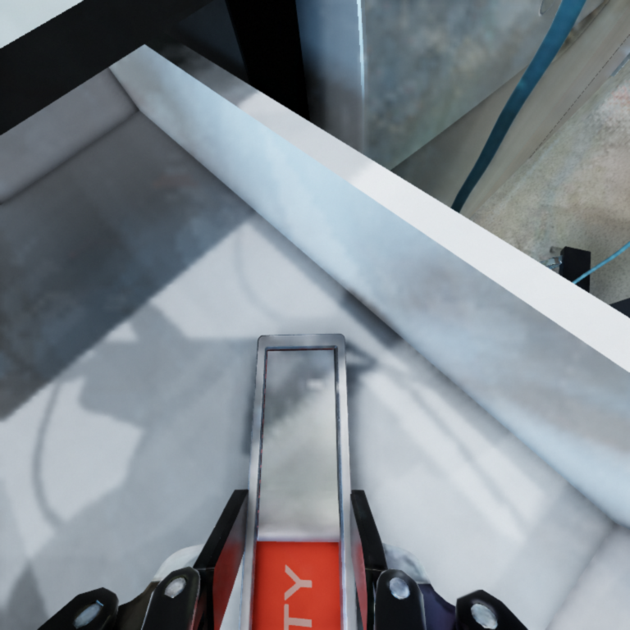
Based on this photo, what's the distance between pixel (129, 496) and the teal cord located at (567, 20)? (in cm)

roughly 30.9 centimeters

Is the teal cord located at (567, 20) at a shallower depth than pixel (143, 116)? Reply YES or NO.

YES.

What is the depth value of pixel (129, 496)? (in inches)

Its depth is about 5.2 inches.

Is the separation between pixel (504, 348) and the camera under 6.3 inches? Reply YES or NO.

YES.

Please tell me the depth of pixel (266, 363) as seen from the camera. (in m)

Approximately 0.124 meters.

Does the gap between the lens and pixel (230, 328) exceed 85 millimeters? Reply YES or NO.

YES.

